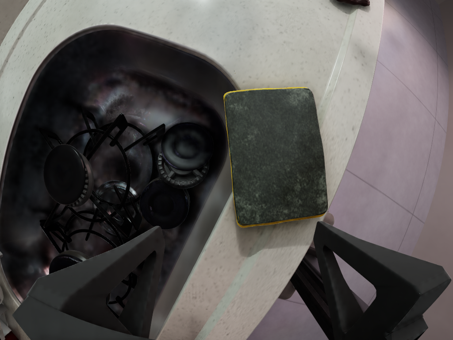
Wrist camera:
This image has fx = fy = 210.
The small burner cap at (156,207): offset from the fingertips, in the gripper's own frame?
0.112 metres left, 0.086 metres down and 0.150 metres forward

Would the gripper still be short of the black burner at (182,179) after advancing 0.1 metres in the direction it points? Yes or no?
yes

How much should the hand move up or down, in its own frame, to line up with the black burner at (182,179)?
0.048 metres down

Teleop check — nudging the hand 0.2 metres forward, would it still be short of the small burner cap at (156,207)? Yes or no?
no

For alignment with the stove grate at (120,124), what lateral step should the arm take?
0.143 metres left

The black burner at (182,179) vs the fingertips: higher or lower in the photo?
higher

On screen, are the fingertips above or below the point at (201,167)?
below

